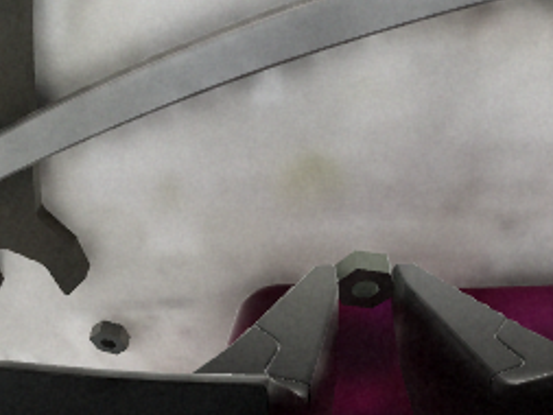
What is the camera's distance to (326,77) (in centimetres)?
10.8

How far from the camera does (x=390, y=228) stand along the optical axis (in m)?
0.136

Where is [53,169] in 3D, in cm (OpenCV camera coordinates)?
(-5.6, -1.0, 12.8)

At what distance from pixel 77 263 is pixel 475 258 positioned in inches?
4.38

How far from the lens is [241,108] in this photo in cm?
11.4

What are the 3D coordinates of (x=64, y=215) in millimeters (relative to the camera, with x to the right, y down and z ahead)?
(-58, 2, 138)

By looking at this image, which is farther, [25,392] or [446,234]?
[446,234]

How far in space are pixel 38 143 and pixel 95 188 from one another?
0.075ft

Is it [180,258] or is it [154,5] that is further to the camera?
[180,258]

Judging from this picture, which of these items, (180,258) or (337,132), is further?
(180,258)

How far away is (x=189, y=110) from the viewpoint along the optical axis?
115 millimetres

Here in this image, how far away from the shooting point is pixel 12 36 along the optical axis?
0.321 ft

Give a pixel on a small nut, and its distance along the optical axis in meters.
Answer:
(366, 291), 0.110 meters

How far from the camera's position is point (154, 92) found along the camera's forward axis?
0.340 feet

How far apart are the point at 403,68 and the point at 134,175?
0.068 meters

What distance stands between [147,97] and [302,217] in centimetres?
5.1

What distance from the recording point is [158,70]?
10.0 cm

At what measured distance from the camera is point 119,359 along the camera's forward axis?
0.186 metres

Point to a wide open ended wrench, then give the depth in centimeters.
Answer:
(1, 62), 10.2 centimeters
